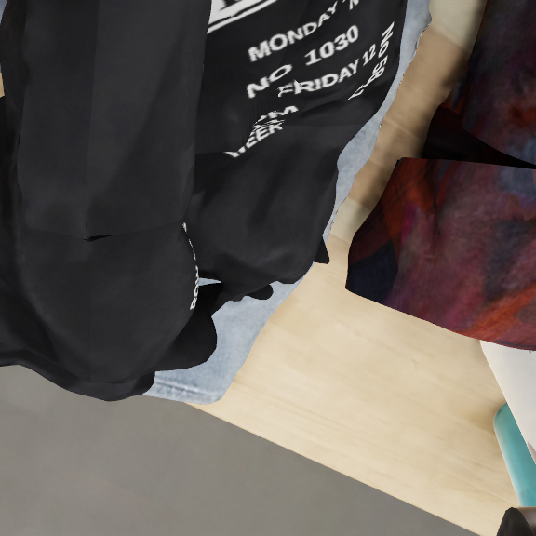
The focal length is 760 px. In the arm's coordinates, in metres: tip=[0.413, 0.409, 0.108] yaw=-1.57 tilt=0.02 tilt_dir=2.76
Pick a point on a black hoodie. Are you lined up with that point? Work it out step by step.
Black hoodie: pixel (60, 179)
Going straight down, the gripper lands at: (151, 82)
Error right in the image ~ -0.026 m
Error up in the image ~ -0.029 m
Image right, in the arm's axes = (cos(yaw), sin(yaw)) = (cos(-1.57), sin(-1.57)) = (0.001, -1.000)
Image up, in the arm's axes = (-sin(yaw), cos(yaw)) = (1.000, 0.001)
Move = error right * image right + error up * image up = -0.026 * (0.001, -1.000) + (-0.029) * (1.000, 0.001) = (-0.029, 0.026) m
New position = tip + move = (0.413, 0.409) + (-0.029, 0.026) = (0.384, 0.435) m
Distance to move = sqrt((-0.029)**2 + 0.026**2) = 0.039 m
Lined up (within 0.02 m)? 0.039 >= 0.02, so no
